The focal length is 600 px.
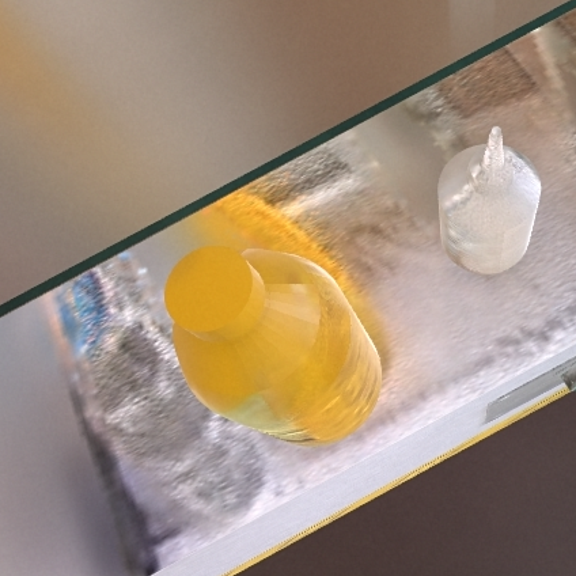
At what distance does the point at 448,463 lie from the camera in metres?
0.744

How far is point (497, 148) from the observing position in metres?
0.268

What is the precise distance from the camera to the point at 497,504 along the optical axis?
2.335 ft

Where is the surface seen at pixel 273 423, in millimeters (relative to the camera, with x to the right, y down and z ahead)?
(-6, 58, 261)

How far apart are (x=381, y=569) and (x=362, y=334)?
0.543 metres

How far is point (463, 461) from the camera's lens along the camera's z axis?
29.12 inches

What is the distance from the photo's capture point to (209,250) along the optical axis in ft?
0.744

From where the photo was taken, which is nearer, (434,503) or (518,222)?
(518,222)

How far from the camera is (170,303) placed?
0.223 m

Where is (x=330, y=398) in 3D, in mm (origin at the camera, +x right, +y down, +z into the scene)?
(19, 49, 266)

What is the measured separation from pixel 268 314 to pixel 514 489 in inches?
23.83

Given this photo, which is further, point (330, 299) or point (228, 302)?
point (330, 299)

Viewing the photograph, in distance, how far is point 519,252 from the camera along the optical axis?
0.332 metres

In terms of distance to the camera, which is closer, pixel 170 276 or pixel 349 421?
pixel 170 276

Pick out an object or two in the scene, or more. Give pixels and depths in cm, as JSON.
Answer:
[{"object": "large white glue bottle", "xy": [484, 230], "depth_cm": 29.7}, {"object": "yellow bottle", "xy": [298, 383], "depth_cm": 24.4}]

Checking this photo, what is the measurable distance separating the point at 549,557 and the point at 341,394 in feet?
1.825

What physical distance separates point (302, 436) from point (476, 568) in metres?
0.516

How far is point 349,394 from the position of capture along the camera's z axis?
285 millimetres
